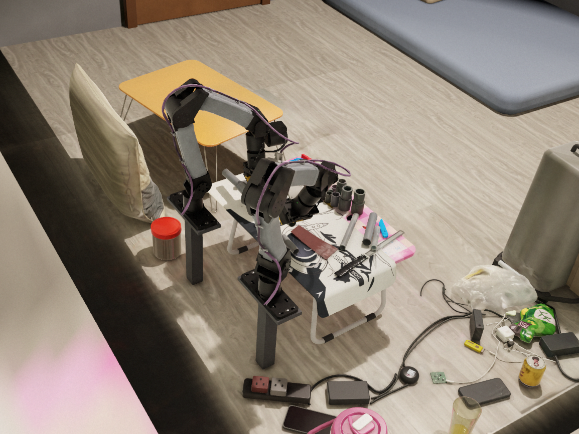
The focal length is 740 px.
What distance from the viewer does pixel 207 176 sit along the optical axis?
2251 millimetres

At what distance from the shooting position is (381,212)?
2910 millimetres

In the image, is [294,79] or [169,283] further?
[294,79]

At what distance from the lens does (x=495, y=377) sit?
2271 mm

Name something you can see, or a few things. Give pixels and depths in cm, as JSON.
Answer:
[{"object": "cushion", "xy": [123, 153], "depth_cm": 246.8}, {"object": "gold drink can", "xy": [531, 371], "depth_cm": 219.9}, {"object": "green snack bag", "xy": [543, 314], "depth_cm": 245.6}, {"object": "plastic bag", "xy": [497, 290], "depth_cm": 250.1}]

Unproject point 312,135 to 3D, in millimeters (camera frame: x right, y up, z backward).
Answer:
(103, 372, -3346)

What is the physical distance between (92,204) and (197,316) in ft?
2.420

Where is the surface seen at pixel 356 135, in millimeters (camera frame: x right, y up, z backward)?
(308, 372, -3366)

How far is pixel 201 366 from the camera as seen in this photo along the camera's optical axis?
2.236 metres

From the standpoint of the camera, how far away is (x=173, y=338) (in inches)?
91.41

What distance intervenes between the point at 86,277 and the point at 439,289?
1221mm

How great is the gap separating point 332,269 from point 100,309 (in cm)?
78.9

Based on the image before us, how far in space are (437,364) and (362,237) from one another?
46.0 cm

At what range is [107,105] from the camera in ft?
8.564

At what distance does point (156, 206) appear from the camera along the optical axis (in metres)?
2.748

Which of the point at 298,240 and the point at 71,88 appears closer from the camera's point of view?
the point at 298,240

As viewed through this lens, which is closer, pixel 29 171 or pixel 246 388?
pixel 246 388

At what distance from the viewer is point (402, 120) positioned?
3504mm
